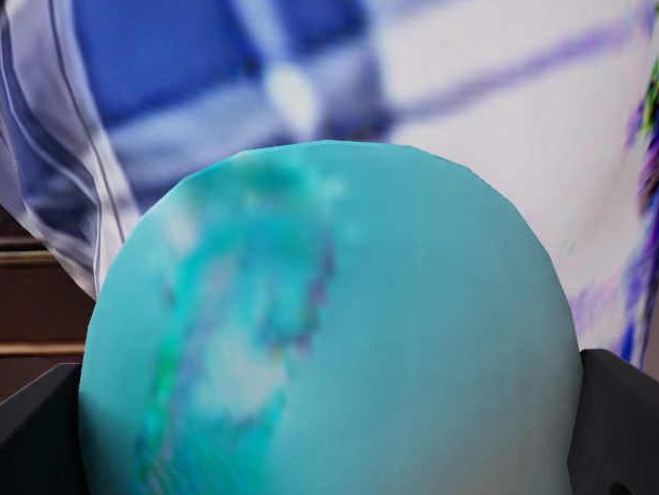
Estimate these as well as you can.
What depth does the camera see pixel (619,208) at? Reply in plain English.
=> Relative to the camera, pixel (619,208) sits at a depth of 0.146 m.
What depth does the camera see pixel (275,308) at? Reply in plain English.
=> Relative to the camera, pixel (275,308) sits at a depth of 0.073 m.
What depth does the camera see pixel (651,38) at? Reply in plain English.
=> Relative to the camera, pixel (651,38) sits at a depth of 0.133 m.
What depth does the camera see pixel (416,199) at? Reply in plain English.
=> Relative to the camera, pixel (416,199) sits at a depth of 0.069 m.
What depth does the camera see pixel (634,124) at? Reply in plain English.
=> Relative to the camera, pixel (634,124) sits at a depth of 0.136 m.
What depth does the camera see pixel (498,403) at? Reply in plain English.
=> Relative to the camera, pixel (498,403) sits at a depth of 0.081 m.
